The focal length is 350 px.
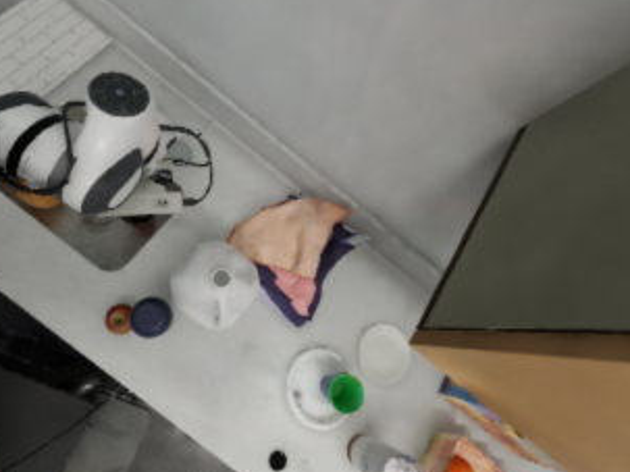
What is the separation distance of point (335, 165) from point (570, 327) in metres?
0.60

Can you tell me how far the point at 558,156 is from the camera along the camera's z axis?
0.39m

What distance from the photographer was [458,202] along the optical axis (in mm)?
687

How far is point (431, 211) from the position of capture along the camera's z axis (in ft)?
2.44

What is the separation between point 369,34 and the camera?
513 mm

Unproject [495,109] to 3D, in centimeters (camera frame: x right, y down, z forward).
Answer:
(23.6, -17.3, 51.2)

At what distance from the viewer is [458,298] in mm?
353

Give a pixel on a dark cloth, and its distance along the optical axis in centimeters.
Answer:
(339, 240), 84.1 centimeters

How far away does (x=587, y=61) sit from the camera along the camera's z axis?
0.42m

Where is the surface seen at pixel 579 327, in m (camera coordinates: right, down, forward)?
(0.157, 0.056, 0.237)

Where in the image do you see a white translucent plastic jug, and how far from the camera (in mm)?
[221, 294], 567 mm

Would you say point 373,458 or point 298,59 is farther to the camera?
point 373,458

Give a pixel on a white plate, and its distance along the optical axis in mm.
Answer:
(329, 362), 845 mm

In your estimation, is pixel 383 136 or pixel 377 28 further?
pixel 383 136

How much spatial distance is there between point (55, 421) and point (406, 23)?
937mm

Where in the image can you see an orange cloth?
[300, 225]

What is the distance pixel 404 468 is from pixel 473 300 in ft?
1.73

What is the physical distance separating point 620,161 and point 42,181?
0.58m

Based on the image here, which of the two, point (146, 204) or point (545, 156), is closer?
point (545, 156)

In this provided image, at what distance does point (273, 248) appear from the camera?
2.603ft

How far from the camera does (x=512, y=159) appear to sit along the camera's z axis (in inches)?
18.35
